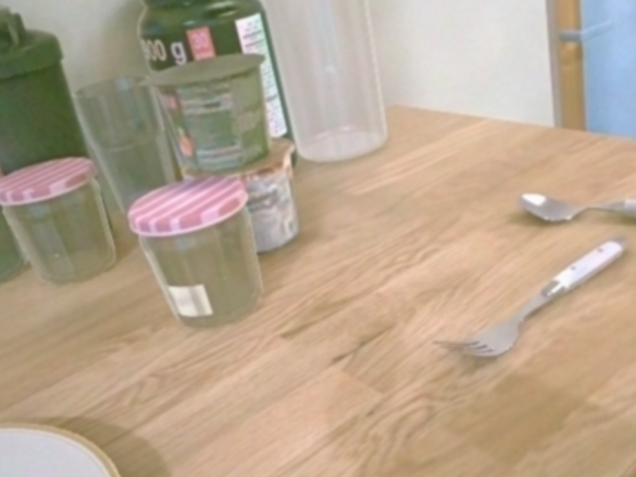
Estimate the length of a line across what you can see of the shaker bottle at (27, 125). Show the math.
Real span ≈ 8.2 cm
Edge pixels: (15, 74), (36, 164)
Span in the image = √((36 - 15)² + (164 - 74)²) = 92 px
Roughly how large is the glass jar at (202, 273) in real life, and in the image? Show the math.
Real span ≈ 7.2 cm
Edge pixels: (160, 286), (257, 258)
Span in the image = √((257 - 160)² + (286 - 258)²) = 101 px
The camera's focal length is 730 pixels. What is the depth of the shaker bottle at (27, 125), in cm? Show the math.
Distance = focal length · real span / span in the image = 730 · 8.2 / 92 = 65.1 cm
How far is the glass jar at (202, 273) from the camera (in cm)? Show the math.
Distance = focal length · real span / span in the image = 730 · 7.2 / 101 = 52.0 cm
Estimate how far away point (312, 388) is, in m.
0.46
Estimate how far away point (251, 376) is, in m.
0.48
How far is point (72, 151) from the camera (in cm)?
68.4
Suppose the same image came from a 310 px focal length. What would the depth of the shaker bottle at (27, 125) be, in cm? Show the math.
Distance = focal length · real span / span in the image = 310 · 8.2 / 92 = 27.6 cm
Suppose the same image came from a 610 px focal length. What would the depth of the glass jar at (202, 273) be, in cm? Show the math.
Distance = focal length · real span / span in the image = 610 · 7.2 / 101 = 43.5 cm
